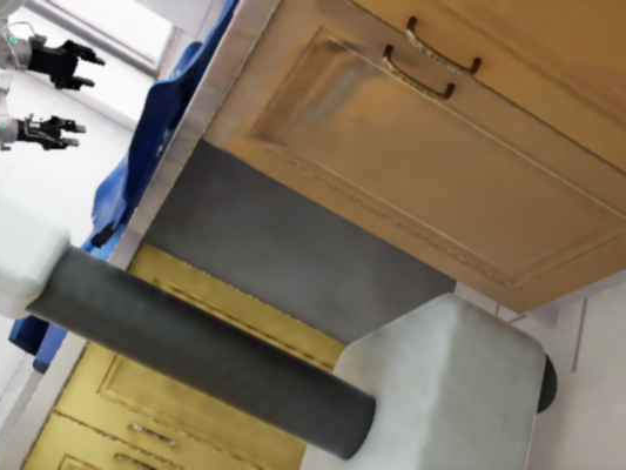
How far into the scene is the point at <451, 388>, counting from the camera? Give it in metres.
Around 1.20m
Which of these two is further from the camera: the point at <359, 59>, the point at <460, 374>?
The point at <460, 374>
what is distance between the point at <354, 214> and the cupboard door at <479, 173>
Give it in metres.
Around 0.27m
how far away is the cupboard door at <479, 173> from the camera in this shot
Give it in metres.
Around 1.11m
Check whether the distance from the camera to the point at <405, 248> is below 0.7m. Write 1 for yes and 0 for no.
0
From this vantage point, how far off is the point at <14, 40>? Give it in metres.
Around 1.29m
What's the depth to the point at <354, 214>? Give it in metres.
Around 1.31m
